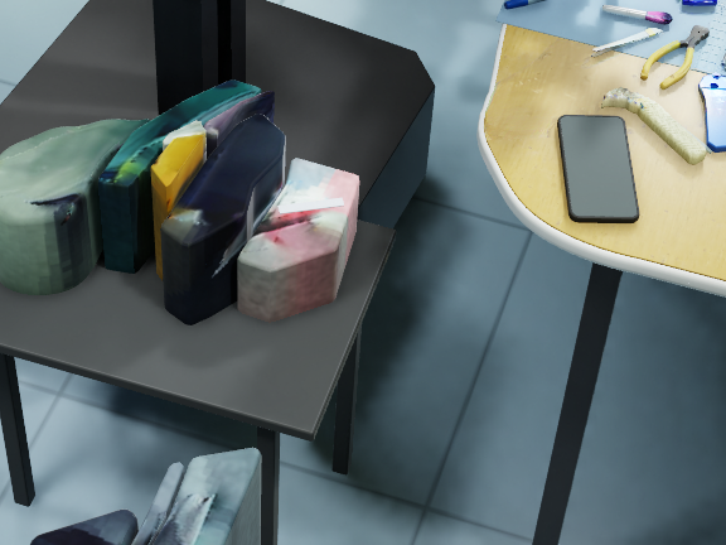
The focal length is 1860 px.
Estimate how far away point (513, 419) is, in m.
2.916
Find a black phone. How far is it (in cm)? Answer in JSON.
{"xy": [600, 198], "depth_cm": 203.7}
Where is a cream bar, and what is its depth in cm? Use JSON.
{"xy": [674, 135], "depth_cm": 209.7}
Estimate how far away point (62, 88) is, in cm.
300.5
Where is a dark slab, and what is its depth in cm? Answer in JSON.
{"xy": [211, 280], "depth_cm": 234.8}
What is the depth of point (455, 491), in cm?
282.2
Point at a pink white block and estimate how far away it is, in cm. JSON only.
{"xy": [284, 279], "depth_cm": 234.5}
